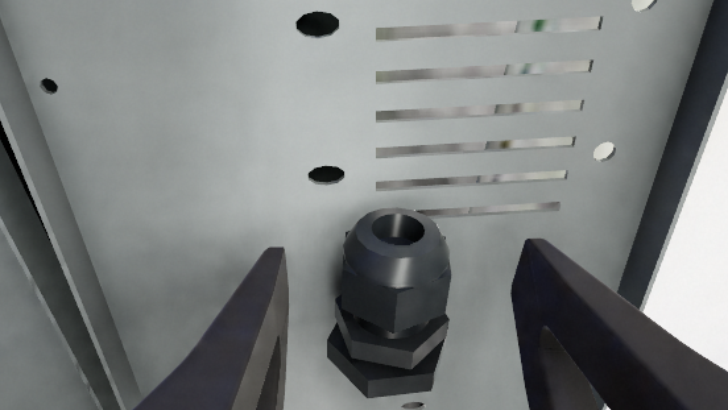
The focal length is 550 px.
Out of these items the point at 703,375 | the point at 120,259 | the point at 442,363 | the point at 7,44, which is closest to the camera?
the point at 703,375

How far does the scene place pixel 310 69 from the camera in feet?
0.288

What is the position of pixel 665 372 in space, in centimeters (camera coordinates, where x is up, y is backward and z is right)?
(-1.7, -5.8, 3.1)

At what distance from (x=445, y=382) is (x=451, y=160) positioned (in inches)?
2.47

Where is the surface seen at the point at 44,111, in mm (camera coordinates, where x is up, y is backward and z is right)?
(15, -87, -52)

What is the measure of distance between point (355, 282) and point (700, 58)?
2.65 inches

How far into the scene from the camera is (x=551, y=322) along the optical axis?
0.268 ft

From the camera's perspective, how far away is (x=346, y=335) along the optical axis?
9.9cm

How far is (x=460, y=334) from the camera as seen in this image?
125 millimetres

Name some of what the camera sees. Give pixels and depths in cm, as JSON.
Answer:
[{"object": "black cable gland", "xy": [409, 347], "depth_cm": 9.5}]

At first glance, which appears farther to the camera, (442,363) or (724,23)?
(442,363)

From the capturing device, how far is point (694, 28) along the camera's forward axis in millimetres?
90

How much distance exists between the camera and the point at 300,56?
0.283 ft

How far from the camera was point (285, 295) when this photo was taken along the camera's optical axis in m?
0.096

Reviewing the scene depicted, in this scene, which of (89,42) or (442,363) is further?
(442,363)

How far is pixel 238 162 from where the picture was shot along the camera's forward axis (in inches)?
3.77

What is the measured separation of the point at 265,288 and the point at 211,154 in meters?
0.029

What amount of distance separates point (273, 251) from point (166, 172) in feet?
0.080
